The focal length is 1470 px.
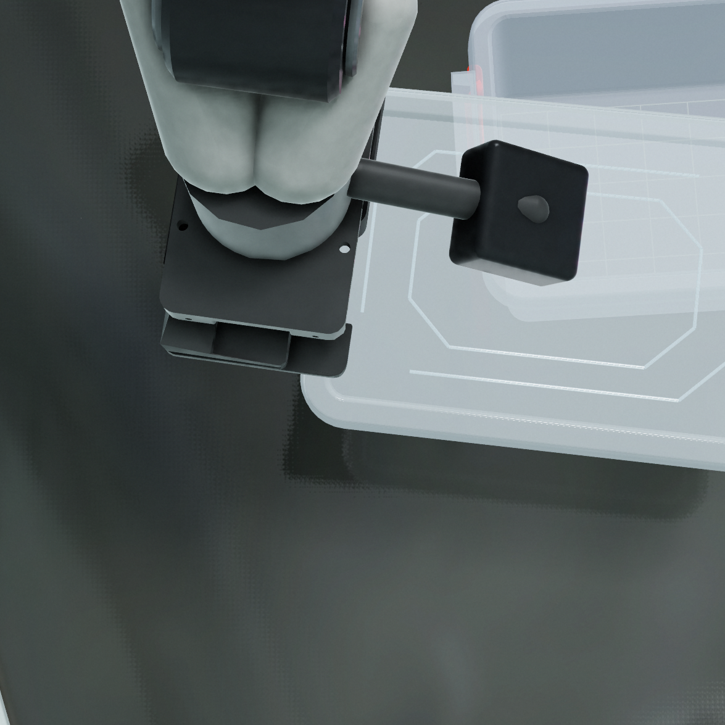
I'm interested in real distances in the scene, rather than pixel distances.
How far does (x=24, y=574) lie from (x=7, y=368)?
0.102 m

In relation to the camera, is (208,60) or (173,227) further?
(173,227)

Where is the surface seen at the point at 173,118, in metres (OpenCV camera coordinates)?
(-0.057, -0.073, 0.442)

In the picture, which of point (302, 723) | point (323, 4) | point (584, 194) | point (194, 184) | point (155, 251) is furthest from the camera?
point (155, 251)

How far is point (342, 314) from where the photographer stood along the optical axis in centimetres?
50.8

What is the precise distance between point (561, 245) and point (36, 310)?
1.060 ft

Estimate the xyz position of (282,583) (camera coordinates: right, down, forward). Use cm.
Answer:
(-3.8, 10.4, 69.7)

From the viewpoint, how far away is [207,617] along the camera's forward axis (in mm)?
697

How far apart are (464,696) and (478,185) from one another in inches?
11.07

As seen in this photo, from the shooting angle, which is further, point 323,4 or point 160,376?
point 160,376

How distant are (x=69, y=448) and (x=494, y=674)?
231 mm

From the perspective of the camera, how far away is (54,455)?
0.717m

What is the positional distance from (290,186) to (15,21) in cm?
37.1

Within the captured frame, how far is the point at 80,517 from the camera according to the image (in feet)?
2.331

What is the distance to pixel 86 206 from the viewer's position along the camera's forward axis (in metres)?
0.742

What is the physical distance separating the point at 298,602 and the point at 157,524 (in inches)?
3.06

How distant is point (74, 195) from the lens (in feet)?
2.439

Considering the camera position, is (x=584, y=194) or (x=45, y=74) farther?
(x=45, y=74)

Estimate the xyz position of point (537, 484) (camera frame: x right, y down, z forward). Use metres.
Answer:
(0.083, 0.058, 0.698)

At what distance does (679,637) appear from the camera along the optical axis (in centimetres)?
68.0

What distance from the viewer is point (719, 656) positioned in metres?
0.677

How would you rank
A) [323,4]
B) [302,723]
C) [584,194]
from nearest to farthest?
[323,4], [584,194], [302,723]

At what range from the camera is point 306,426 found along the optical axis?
71.2 cm
